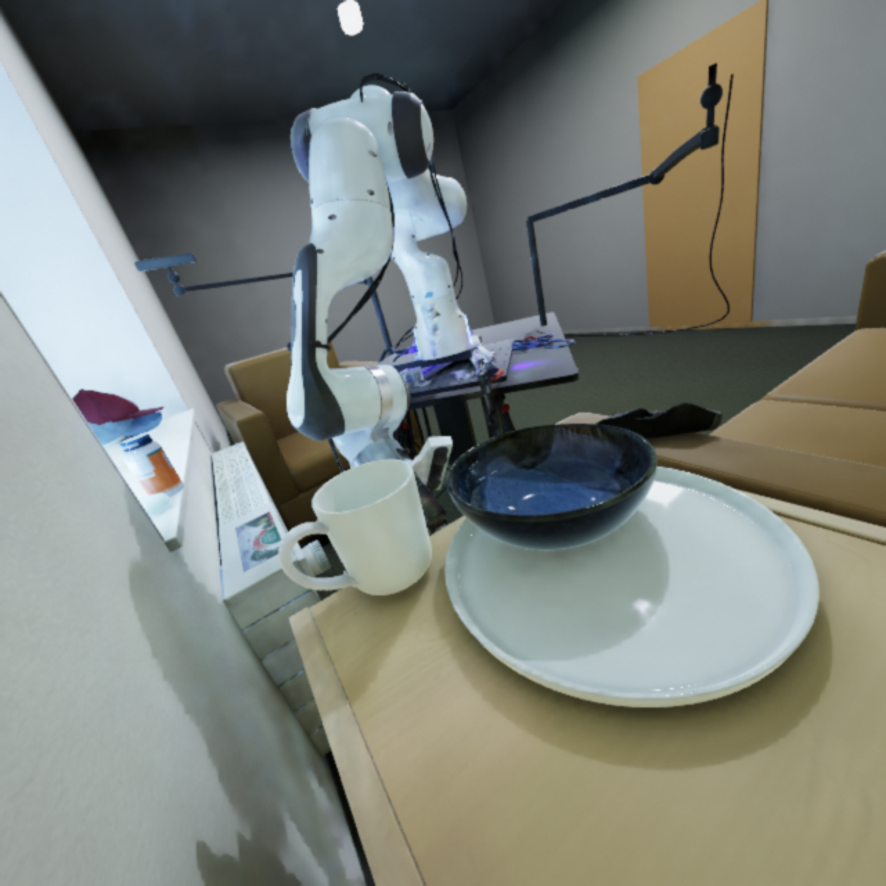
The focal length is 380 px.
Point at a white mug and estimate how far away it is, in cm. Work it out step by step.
Location: (370, 512)
Edge pixels: (278, 552), (424, 517)
Apparent span = sqrt((424 - 278)^2 + (552 - 517)^2) = 150 px
Actual span: about 12.2 cm
Distance from the camera = focal length * actual span / apparent span = 380 * 12.2 / 150 = 30.9 cm
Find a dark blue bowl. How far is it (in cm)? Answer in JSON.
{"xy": [553, 483], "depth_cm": 41.7}
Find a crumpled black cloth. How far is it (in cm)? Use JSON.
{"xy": [690, 414], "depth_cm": 53.5}
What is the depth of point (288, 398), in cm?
52.3
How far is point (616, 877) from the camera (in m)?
0.163
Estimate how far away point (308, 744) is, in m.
0.717
